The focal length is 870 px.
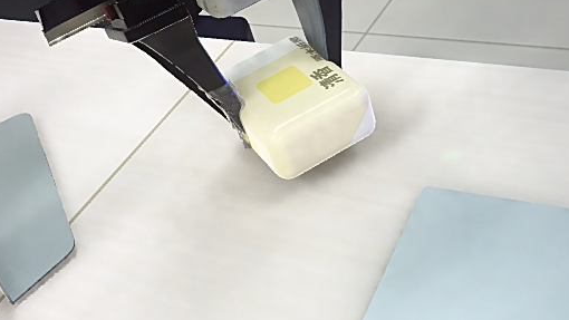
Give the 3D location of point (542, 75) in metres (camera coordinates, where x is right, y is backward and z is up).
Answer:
(0.122, -0.412, 0.040)

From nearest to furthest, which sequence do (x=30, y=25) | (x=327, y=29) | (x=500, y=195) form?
(x=500, y=195), (x=327, y=29), (x=30, y=25)

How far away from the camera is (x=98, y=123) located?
1.586 ft

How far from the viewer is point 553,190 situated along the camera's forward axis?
35.6 cm

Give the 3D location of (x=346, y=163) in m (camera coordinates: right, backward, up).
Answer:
(0.028, -0.402, -0.001)

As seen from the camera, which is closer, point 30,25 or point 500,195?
point 500,195

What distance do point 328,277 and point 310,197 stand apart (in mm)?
49

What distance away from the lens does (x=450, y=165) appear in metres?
0.383

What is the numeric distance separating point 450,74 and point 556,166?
0.284 feet

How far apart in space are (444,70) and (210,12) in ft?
0.565

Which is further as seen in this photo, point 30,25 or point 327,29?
point 30,25

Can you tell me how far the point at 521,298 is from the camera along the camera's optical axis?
0.313 metres

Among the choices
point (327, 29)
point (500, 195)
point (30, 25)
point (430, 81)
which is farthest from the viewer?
point (30, 25)

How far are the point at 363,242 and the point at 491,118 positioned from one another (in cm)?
8.9

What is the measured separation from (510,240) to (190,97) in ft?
0.688

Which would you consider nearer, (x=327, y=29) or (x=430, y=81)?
(x=327, y=29)

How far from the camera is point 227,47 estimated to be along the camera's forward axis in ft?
1.669

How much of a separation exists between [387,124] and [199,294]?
123 mm

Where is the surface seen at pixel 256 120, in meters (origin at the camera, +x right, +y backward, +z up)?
(-0.012, -0.381, 0.017)

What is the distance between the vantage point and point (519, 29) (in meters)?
1.741

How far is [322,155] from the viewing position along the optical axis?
0.383m

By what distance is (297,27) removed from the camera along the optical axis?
1.974 metres

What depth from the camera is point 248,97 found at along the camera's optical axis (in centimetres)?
39.4
